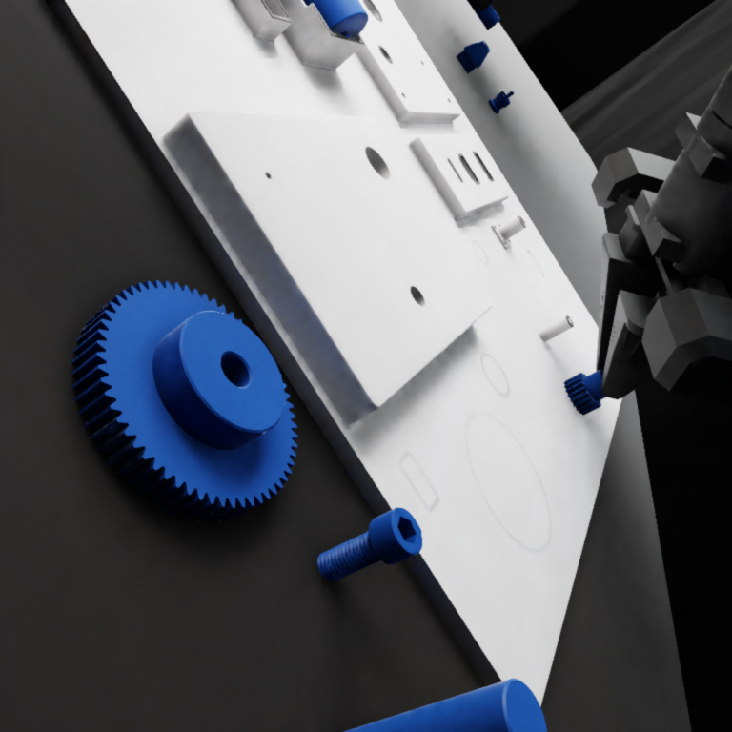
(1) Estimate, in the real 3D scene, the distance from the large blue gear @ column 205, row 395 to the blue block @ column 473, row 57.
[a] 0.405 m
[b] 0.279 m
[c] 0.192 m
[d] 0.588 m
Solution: [d]
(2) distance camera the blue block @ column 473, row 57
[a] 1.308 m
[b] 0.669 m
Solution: [b]
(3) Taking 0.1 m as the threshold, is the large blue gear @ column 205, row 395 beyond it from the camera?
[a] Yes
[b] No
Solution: [a]
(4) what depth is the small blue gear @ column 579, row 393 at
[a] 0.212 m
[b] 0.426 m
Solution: [b]
